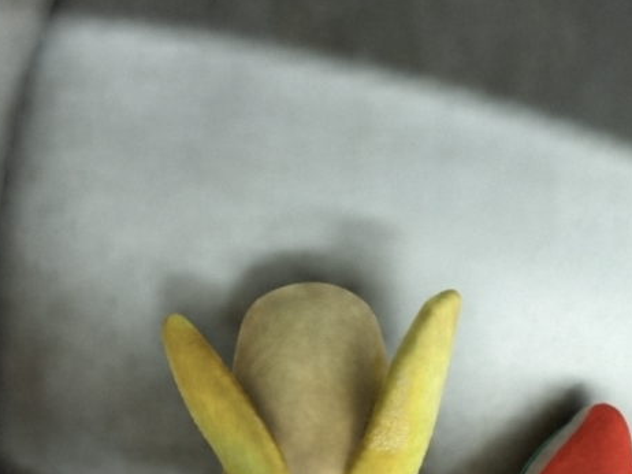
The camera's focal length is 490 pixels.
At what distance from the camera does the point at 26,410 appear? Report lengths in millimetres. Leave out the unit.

166

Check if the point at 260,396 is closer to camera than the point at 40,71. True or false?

true

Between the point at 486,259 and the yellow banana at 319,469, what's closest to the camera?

yellow banana at 319,469

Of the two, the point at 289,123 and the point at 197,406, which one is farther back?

point at 289,123

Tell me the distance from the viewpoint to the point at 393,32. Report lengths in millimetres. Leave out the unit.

142

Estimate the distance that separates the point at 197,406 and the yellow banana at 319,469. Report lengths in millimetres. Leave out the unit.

34

